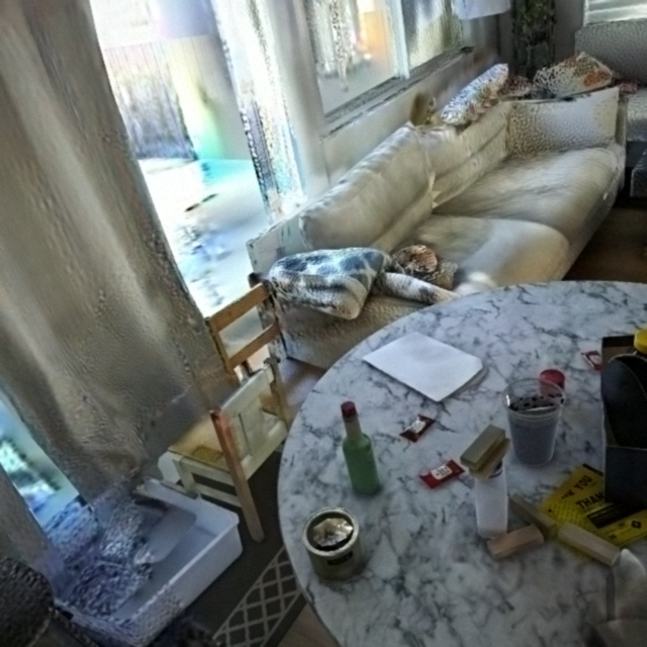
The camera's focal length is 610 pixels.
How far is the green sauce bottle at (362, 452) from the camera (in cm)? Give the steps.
Real size ≈ 4.8 cm
Opposite edges: (344, 457), (373, 450)
Size in the image = √((373 - 344)² + (457 - 450)²) = 30 px
Distance from the camera = focal length × real size / size in the image = 610 × 4.8 / 30 = 97.6 cm
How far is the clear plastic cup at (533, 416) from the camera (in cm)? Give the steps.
Real size ≈ 14.2 cm
Opposite edges: (533, 378), (533, 466)
Size in the image = 466 - 378 = 88 px
Distance from the camera = focal length × real size / size in the image = 610 × 14.2 / 88 = 98.4 cm
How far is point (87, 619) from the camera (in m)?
1.707
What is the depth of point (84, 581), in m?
1.774
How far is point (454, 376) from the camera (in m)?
1.215
